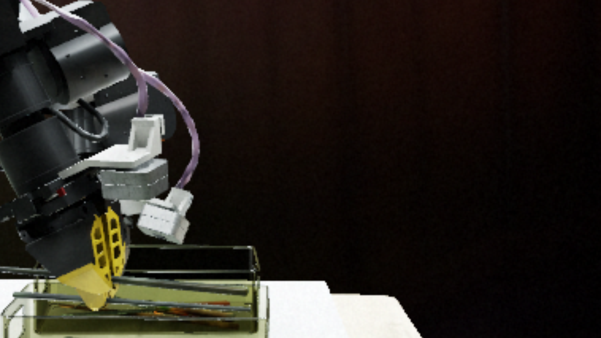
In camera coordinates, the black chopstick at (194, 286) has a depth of 3 ft.
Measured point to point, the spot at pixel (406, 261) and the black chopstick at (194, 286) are 5 ft apart.
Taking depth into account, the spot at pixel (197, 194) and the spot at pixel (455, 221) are 2 ft apart.
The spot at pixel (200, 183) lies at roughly 8 ft from the camera.
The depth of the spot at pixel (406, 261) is 8 ft.
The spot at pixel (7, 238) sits 9 ft from the camera.
